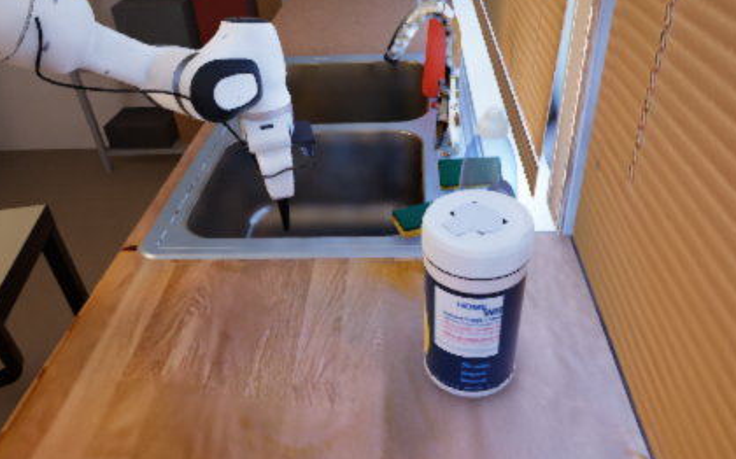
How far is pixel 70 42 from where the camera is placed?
654 millimetres

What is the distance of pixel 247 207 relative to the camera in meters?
1.247

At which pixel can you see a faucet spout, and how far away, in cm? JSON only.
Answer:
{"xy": [426, 9], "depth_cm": 102.5}

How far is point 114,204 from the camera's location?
8.786 feet

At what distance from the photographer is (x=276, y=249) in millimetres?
860

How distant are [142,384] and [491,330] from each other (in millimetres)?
403

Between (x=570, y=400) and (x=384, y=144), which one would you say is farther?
(x=384, y=144)

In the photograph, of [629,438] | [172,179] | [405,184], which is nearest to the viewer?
[629,438]

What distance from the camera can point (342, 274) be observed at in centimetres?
81.0

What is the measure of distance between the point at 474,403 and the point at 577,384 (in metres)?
0.118

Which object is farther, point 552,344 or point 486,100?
point 486,100

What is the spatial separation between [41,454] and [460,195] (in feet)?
1.666

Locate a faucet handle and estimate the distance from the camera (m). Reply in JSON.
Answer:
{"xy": [451, 112], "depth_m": 1.019}

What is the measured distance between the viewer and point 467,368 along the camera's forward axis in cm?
59.8

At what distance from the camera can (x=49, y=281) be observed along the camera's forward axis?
2.244 m

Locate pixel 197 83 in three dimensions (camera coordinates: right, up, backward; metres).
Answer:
(-0.231, 0.198, -0.793)

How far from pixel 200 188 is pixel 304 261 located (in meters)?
0.295

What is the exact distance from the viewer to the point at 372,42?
1.619 meters

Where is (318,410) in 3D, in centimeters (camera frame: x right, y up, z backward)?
(-5.4, -19.6, -62.5)
